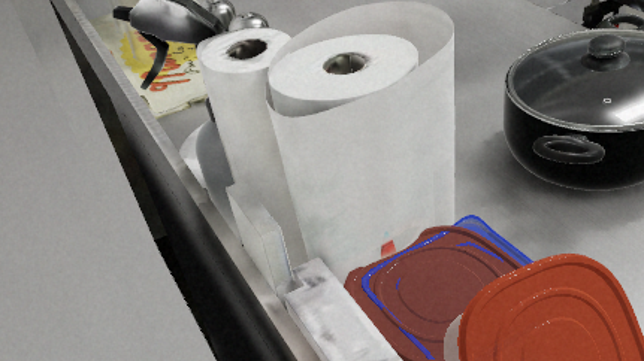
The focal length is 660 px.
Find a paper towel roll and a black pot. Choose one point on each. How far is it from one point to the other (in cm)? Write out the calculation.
Paper towel roll: at (360, 108), depth ~ 56.1 cm
Black pot: at (638, 157), depth ~ 81.2 cm
Difference in the image plane ~ 33.6 cm
Depth difference = 81.2 - 56.1 = 25.1 cm
Total distance = sqrt(difference in the image plane**2 + depth difference**2) = sqrt(33.6**2 + 25.1**2) = 41.9 cm
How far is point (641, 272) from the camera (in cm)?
76.3
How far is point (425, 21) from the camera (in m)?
0.67
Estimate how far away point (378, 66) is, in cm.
58.9
